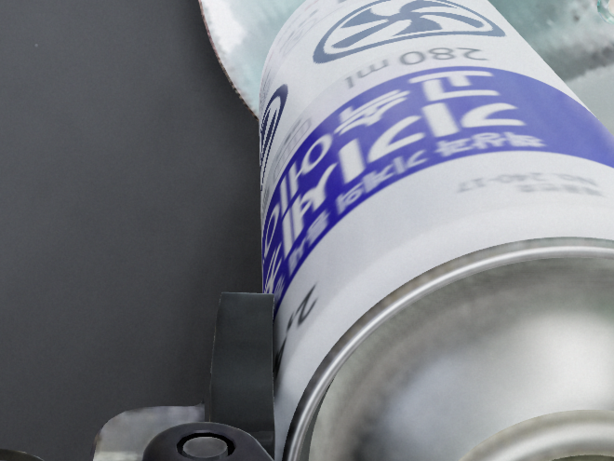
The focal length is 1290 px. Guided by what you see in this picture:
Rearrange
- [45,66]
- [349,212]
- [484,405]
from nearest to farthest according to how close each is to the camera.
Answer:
1. [484,405]
2. [349,212]
3. [45,66]

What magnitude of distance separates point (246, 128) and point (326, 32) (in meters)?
0.117

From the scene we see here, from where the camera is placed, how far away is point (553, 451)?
12.0cm

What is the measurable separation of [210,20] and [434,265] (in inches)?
8.02

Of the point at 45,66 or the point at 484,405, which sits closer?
the point at 484,405

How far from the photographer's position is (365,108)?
0.185 meters

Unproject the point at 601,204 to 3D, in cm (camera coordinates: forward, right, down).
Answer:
(13.6, 3.1, -0.3)

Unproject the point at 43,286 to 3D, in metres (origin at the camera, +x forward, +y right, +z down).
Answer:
(0.373, -0.076, 0.016)

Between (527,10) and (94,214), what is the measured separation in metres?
0.133

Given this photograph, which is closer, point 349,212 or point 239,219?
point 349,212

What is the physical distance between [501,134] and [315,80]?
6.4 cm

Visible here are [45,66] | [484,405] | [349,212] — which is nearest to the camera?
[484,405]

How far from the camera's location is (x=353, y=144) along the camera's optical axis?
6.87 inches

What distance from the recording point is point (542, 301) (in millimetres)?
129

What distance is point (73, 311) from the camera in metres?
0.376

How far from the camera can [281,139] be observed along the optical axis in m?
0.213

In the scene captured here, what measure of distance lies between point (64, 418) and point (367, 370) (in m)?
0.271

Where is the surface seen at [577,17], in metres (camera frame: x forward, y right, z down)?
(0.326, 0.068, -0.054)

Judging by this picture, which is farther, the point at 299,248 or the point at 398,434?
the point at 299,248

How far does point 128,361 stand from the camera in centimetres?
38.3

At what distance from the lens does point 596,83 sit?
0.332 meters

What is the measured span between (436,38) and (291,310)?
0.249ft

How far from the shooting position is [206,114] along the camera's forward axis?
355 millimetres
